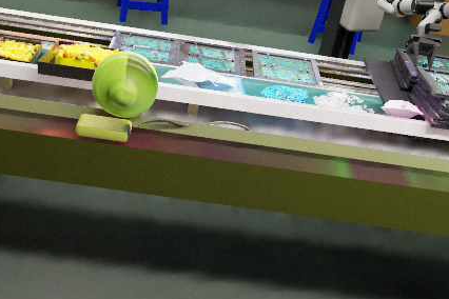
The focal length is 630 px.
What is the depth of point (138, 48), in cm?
238.3
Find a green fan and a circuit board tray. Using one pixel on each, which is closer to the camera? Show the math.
Green fan: at (122, 92), depth ≈ 171.9 cm
Circuit board tray: at (444, 85), depth ≈ 212.8 cm
Depths: 171.9 < 212.8
Answer: green fan
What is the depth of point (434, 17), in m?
2.110
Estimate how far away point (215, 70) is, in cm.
232.3
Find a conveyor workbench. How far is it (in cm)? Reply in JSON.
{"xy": [89, 23], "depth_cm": 251.0}
